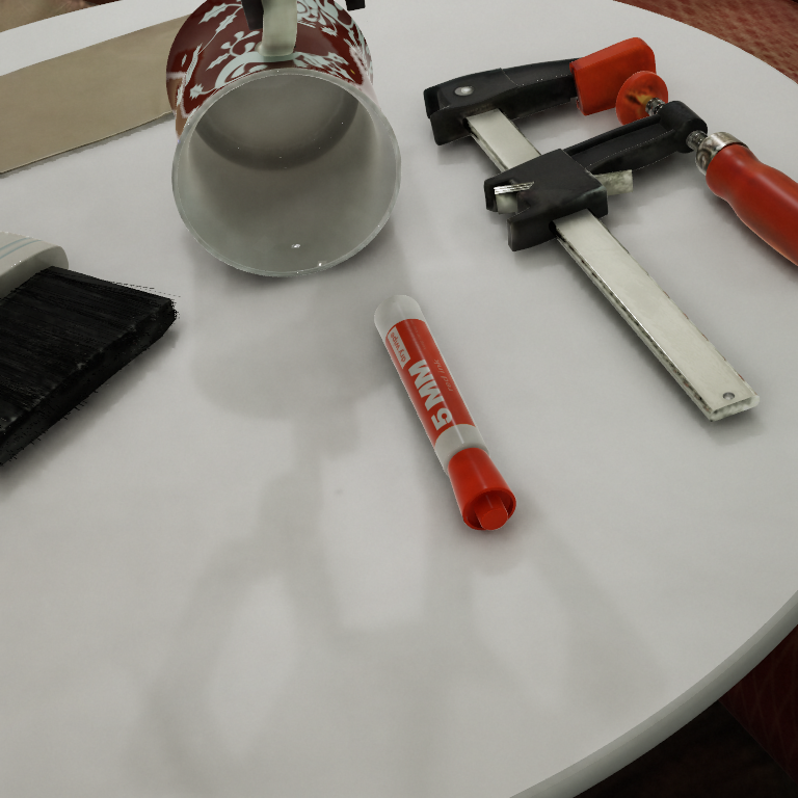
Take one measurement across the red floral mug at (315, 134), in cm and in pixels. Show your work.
Physical span ≈ 8.5 cm
Edge pixels: (175, 142), (392, 130)
Span in pixels = sqrt((392 - 175)^2 + (142 - 130)^2) = 217 px
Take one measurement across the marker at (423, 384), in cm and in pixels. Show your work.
Physical span ≈ 1.7 cm
Edge pixels: (407, 392), (450, 371)
Span in pixels = sqrt((450 - 407)^2 + (392 - 371)^2) = 48 px
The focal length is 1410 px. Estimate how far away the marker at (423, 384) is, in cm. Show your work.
Distance from the camera = focal length * physical span / span in pixels = 1410 * 1.7 / 48 = 49.9 cm
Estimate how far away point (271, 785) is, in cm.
39.7
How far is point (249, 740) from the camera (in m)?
0.409
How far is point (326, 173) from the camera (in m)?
0.629
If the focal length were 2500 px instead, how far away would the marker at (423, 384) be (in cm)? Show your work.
Distance from the camera = focal length * physical span / span in pixels = 2500 * 1.7 / 48 = 88.5 cm
